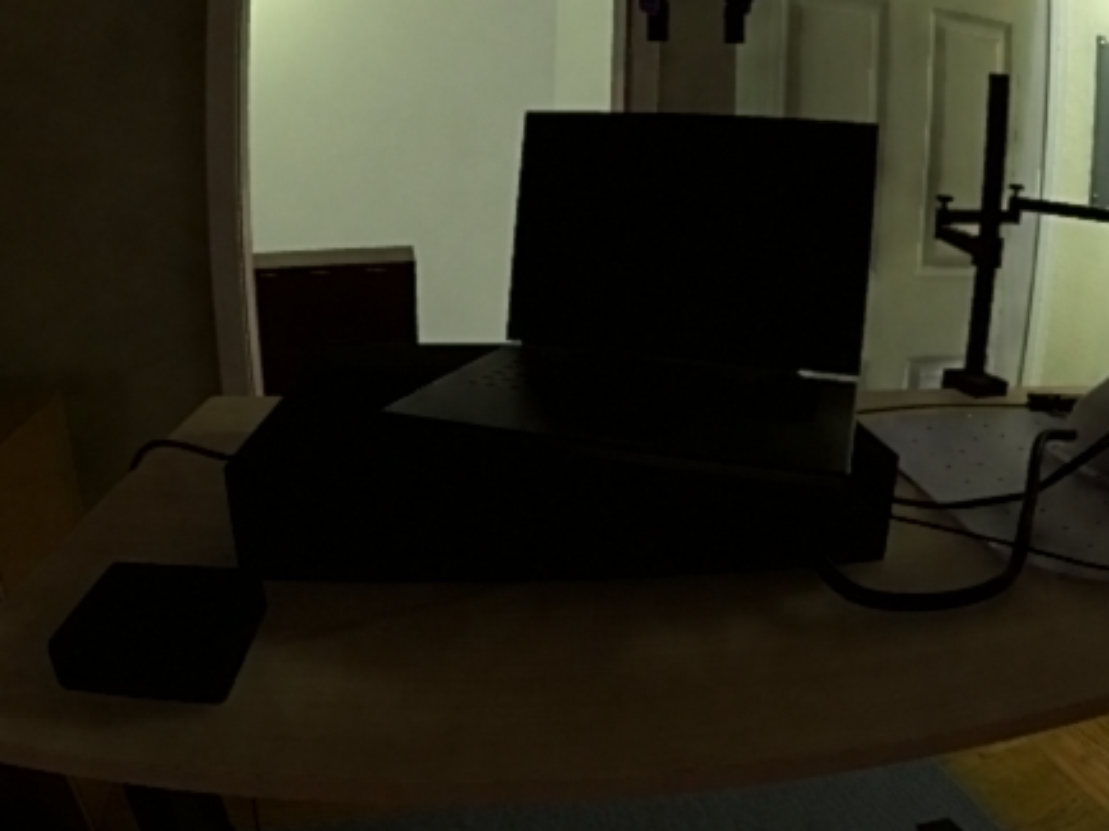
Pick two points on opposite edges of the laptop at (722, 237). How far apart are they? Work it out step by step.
Physical span ≈ 33.7 cm
Edges: (516, 220), (871, 250)
Span in pixels = √((871 - 516)² + (250 - 220)²) = 356 px
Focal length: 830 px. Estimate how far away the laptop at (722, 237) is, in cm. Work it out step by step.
Distance from the camera = focal length · physical span / span in pixels = 830 · 33.7 / 356 = 78.6 cm
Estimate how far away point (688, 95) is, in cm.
166.2
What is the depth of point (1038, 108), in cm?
176.1
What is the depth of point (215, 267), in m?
1.46
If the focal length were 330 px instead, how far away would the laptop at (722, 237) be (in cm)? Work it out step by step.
Distance from the camera = focal length · physical span / span in pixels = 330 · 33.7 / 356 = 31.2 cm
